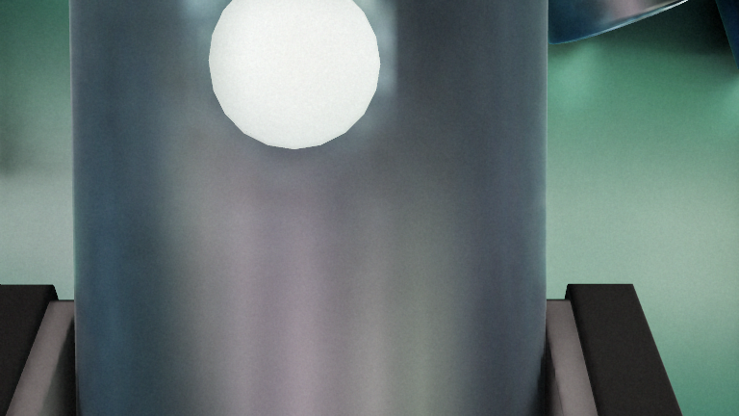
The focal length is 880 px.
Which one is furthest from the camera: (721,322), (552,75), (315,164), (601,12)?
(721,322)

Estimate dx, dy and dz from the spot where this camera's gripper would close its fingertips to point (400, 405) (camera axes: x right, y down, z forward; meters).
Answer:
(0.008, -0.003, -0.028)

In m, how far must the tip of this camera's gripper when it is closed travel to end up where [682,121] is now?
0.232

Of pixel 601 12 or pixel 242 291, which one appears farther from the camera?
pixel 601 12

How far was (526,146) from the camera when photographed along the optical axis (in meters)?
0.078

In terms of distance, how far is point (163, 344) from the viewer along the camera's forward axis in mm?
70

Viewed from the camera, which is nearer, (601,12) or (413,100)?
(413,100)

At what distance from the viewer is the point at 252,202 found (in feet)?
0.222

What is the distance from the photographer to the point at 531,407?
0.263 feet

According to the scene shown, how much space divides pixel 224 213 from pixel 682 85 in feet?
0.842

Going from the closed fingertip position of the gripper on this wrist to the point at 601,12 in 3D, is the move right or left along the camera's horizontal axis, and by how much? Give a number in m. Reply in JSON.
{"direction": "right", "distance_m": 0.068}

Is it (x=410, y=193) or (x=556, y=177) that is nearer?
(x=410, y=193)

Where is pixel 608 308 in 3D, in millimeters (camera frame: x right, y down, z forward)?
(23, 10, 86)

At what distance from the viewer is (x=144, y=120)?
0.232 ft

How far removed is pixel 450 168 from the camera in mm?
71

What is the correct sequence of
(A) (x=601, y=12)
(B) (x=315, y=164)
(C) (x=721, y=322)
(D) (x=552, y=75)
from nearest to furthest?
1. (B) (x=315, y=164)
2. (A) (x=601, y=12)
3. (D) (x=552, y=75)
4. (C) (x=721, y=322)

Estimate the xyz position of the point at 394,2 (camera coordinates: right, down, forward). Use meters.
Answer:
(0.002, -0.016, 0.068)

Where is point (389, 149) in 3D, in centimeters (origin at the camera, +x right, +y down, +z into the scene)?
(0.2, -0.5, 6.8)

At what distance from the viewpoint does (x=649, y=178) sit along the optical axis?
29.6 centimetres

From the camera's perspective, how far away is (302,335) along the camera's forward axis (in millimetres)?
68

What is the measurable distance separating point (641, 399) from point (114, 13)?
2.20 inches

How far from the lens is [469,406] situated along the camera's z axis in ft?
0.238

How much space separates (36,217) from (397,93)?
0.738ft

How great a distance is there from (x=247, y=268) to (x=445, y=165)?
18mm

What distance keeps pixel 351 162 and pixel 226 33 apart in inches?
0.53

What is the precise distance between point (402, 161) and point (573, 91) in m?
0.231

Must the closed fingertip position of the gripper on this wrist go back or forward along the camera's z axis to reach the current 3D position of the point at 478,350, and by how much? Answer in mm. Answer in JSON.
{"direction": "back", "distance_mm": 24}
